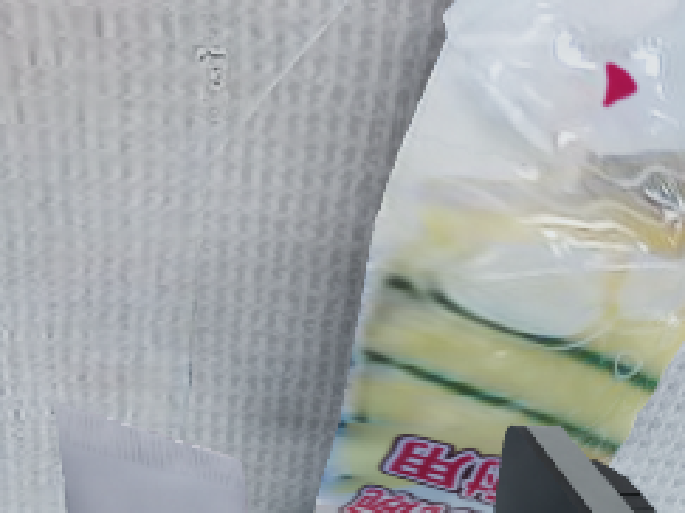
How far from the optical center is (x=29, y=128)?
1.096 ft

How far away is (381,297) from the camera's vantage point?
1.073ft

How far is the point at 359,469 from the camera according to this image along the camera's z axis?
1.207 feet

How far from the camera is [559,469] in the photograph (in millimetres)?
132

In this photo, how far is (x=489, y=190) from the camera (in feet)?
1.01

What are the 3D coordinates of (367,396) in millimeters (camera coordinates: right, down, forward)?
(8, 49, 349)

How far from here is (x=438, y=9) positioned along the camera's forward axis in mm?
327

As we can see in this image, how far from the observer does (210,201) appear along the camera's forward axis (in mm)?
357

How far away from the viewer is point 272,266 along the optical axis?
14.78 inches

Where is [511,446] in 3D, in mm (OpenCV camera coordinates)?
(24, 28, 147)

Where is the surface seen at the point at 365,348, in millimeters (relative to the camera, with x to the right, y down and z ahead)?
(7, 31, 339)

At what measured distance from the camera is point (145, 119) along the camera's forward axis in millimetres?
337

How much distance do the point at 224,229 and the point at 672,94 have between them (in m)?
0.15

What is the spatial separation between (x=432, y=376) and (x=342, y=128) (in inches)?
3.49
